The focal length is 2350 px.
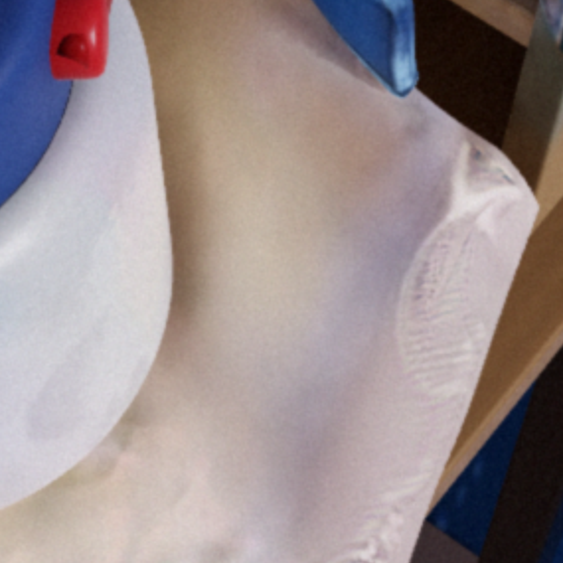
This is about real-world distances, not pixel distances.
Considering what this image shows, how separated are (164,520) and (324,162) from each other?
8.5cm

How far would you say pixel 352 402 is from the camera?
0.465 m

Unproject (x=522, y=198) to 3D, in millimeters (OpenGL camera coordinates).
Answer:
(46, 16, -445)

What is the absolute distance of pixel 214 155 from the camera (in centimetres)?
48.1

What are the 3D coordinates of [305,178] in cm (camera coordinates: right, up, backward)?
(0.5, 2.0, -45.7)

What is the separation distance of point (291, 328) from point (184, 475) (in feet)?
0.148

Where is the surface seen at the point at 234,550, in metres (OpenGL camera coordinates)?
(-0.010, -0.055, -0.480)

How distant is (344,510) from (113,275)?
7.9cm

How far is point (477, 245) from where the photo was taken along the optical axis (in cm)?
44.5

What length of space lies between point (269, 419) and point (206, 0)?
0.285 feet

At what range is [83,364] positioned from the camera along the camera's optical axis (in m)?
0.442

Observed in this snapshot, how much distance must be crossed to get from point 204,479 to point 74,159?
4.09 inches

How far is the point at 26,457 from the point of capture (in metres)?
0.454

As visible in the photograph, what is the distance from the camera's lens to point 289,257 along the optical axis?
462mm

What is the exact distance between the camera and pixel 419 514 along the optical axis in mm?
481

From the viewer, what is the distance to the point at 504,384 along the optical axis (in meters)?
0.515

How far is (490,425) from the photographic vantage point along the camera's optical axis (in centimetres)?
51.6
